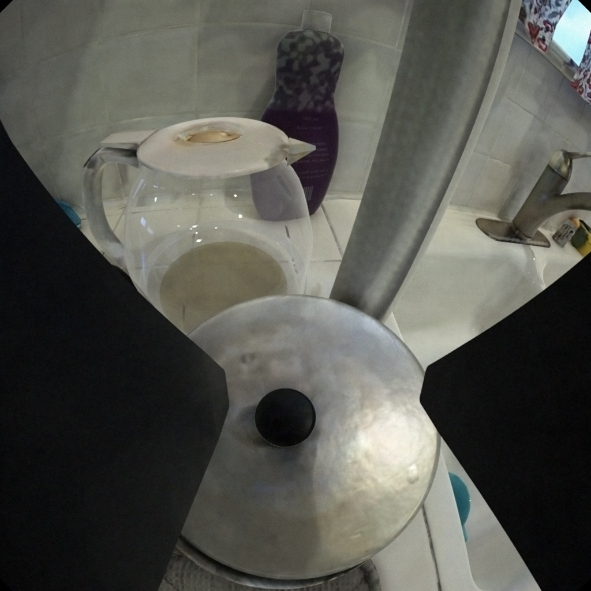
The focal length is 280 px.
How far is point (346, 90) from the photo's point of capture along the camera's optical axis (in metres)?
0.27

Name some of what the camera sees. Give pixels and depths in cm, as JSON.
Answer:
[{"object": "faucet", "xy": [556, 174], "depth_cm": 30.5}, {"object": "clear pitcher", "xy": [202, 192], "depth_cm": 13.6}, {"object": "tall gray tube", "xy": [369, 277], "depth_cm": 15.8}]

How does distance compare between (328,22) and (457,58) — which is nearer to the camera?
(457,58)

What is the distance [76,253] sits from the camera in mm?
20

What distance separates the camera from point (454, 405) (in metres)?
0.05

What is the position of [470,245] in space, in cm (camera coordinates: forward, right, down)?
(37.0, 26.7, -7.6)

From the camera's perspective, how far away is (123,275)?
190 millimetres

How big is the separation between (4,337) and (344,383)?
13.3 centimetres

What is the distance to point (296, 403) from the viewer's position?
3.69 inches

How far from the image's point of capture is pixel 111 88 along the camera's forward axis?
0.21m

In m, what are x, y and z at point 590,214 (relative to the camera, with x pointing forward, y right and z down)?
(0.490, 0.897, -0.246)

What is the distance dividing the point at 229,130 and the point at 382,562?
317 millimetres

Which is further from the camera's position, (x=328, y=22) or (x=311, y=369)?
(x=328, y=22)

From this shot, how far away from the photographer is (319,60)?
20.0 cm

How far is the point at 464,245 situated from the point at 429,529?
1.215 feet

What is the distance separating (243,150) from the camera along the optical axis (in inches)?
5.46

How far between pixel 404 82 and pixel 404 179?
44mm

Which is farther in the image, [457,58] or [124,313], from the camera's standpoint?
[457,58]
